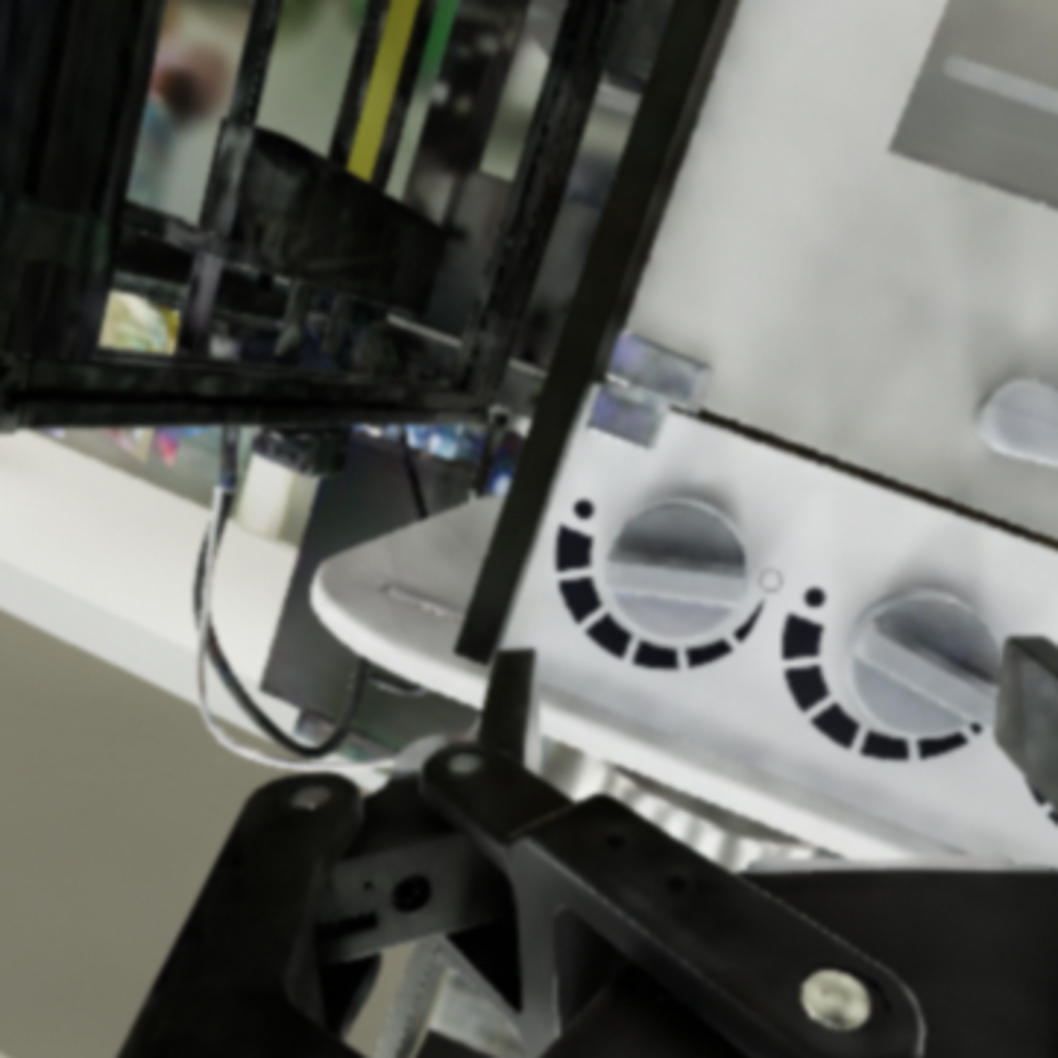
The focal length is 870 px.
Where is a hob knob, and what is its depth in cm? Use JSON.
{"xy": [912, 637], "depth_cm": 23.4}
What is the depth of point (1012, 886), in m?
0.091
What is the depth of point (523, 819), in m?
0.100
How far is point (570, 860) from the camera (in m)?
0.087
